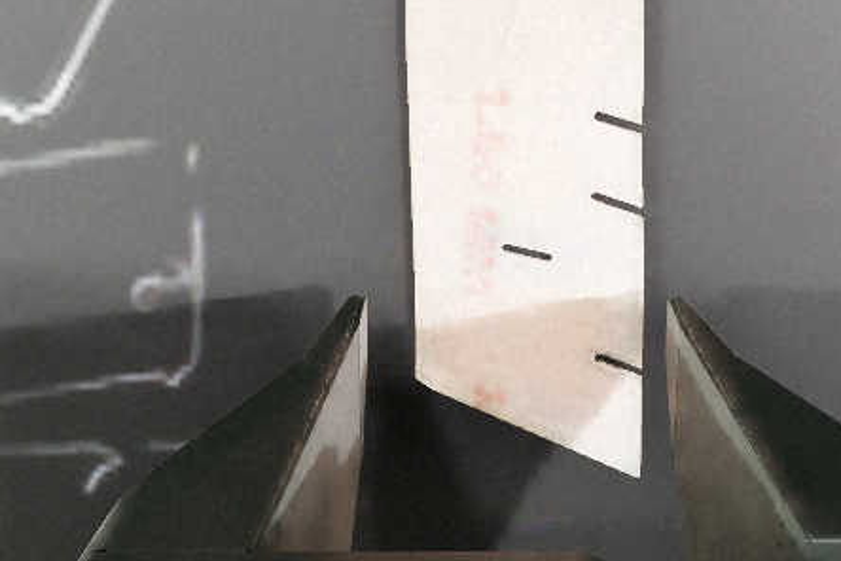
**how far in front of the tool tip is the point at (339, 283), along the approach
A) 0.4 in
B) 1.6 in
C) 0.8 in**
A

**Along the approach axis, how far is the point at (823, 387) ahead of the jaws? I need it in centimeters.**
0.8 cm

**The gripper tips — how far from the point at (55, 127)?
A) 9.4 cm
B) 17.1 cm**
A

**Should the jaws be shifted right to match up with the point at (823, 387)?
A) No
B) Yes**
B

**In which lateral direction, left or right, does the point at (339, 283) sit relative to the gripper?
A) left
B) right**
A

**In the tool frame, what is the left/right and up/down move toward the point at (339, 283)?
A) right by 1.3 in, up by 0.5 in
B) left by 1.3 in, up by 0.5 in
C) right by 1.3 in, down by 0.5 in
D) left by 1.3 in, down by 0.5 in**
B

